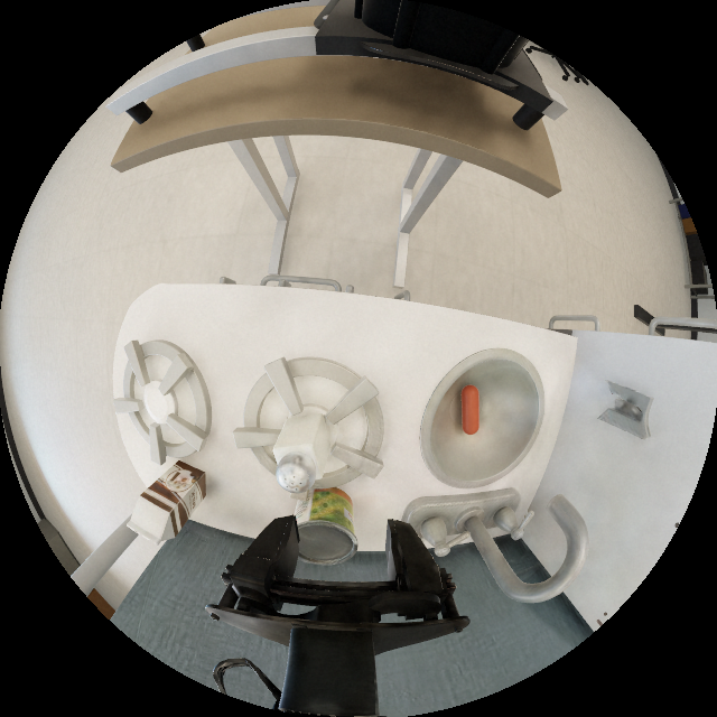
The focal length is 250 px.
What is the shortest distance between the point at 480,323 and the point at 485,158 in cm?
14.9

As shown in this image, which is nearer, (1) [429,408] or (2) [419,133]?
(2) [419,133]

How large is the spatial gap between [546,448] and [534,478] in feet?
0.152

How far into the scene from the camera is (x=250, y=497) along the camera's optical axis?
229mm

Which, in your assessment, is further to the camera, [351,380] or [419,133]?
[351,380]

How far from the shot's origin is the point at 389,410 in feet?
0.735

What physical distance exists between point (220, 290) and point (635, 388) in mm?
422

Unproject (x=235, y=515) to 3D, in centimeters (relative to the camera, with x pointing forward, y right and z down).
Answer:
(23.2, -14.7, 18.9)

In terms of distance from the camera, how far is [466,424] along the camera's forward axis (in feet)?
0.888

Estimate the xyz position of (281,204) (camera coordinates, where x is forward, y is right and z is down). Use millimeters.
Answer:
(549, -202, -406)

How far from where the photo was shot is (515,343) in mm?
223

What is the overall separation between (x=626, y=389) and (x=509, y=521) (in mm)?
196

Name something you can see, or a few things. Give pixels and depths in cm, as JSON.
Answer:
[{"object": "sink bowl", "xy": [490, 462], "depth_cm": 26.0}, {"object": "tap handle", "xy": [436, 528], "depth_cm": 21.0}, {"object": "spout", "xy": [475, 525], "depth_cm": 20.9}, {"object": "silver-capped container", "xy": [299, 437], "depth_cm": 16.5}, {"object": "toy sausage", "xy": [471, 428], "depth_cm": 26.8}]

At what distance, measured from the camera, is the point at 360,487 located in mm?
233

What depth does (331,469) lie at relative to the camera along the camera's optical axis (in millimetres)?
227

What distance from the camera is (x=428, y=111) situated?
108 millimetres

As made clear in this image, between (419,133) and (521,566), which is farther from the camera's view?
(521,566)

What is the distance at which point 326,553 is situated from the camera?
0.182m
